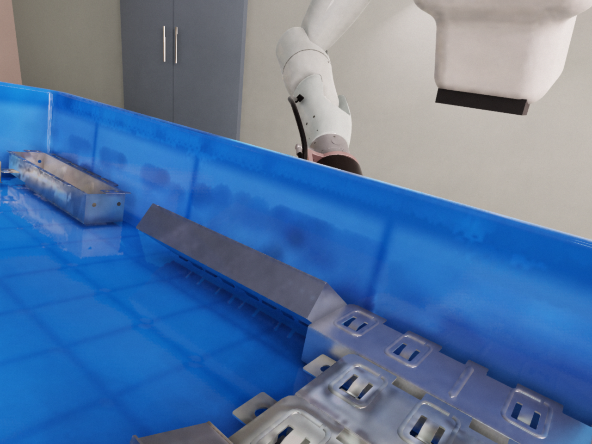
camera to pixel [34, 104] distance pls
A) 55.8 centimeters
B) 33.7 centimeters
B)

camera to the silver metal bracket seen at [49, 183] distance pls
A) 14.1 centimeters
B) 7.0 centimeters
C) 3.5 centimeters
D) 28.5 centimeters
D)

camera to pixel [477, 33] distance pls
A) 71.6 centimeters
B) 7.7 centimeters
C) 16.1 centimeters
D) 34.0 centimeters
A)

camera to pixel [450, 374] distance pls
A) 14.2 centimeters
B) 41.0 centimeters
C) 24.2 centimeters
A)

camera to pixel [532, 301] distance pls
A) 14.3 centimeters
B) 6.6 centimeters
A)

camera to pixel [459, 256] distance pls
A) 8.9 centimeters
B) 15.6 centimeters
B)

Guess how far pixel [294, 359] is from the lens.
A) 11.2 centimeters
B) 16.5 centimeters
B)

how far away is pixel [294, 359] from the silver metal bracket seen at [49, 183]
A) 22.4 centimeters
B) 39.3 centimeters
A)

